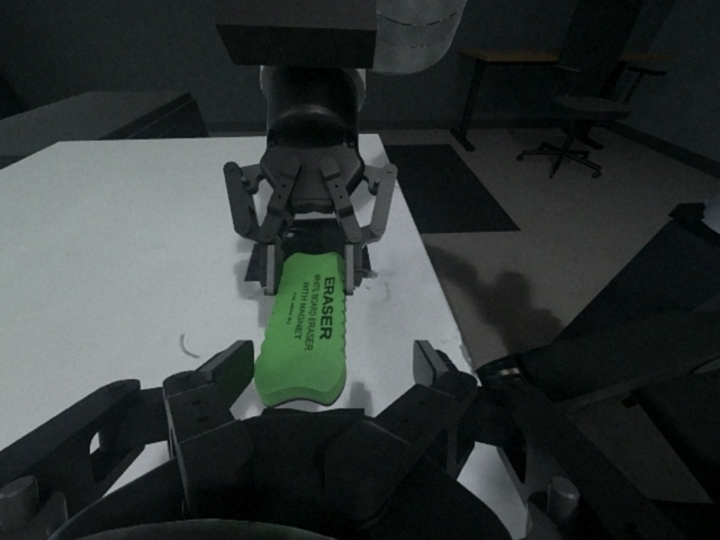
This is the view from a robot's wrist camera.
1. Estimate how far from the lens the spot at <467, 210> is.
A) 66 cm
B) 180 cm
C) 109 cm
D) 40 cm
B
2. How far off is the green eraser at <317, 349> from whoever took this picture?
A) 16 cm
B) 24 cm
A
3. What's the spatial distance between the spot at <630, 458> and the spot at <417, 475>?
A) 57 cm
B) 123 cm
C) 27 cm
B
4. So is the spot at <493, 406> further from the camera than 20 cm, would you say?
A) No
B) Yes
A
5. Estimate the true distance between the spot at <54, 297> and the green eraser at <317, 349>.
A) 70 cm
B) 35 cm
B
